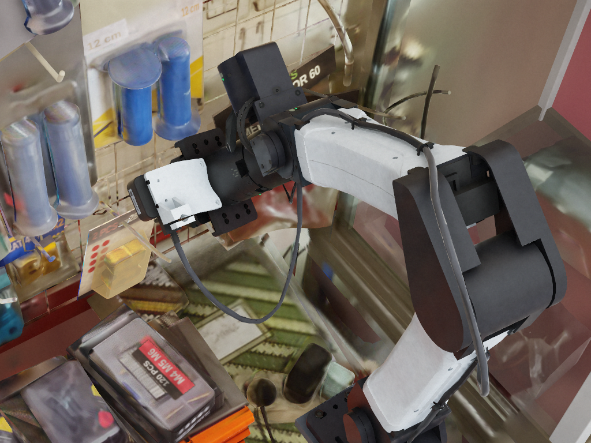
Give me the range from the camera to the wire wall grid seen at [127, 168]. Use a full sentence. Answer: The range from the camera to the wire wall grid seen at [127, 168] is 108.5 cm.
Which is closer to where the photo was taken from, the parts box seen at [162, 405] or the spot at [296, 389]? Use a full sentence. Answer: In this photo, of the parts box seen at [162, 405] and the spot at [296, 389], the one closer to the camera is the parts box seen at [162, 405].
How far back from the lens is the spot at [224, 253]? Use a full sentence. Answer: The camera is separated from the spot at [224, 253] by 139.2 cm.
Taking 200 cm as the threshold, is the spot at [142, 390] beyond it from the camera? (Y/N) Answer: N
